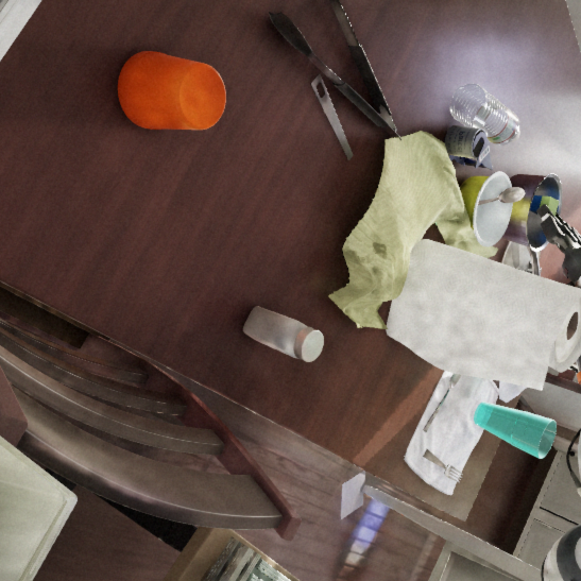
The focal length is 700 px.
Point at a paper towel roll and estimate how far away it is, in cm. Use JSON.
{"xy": [479, 295], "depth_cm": 106.0}
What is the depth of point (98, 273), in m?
0.73
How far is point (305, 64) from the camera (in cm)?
88.2
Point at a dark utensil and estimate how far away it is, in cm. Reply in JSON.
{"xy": [375, 92], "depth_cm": 98.5}
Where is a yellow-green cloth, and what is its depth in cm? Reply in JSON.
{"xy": [405, 186], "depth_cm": 103.1}
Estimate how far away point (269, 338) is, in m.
0.88
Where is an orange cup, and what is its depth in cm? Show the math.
Position in the image: (149, 79)
Opposite edges: (118, 90), (224, 90)
Span in pixels = 224 - 118 = 106 px
Real span ≈ 10.6 cm
Distance = focal length · real span / span in pixels = 700 · 10.6 / 106 = 70.0 cm
